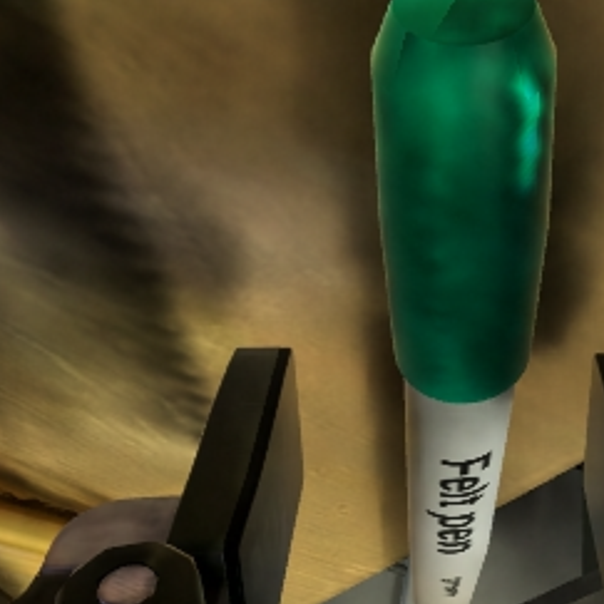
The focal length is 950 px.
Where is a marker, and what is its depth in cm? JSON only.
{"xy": [456, 433], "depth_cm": 12.5}
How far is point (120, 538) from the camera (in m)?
0.09
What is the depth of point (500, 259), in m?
0.10
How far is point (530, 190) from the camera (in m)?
0.09
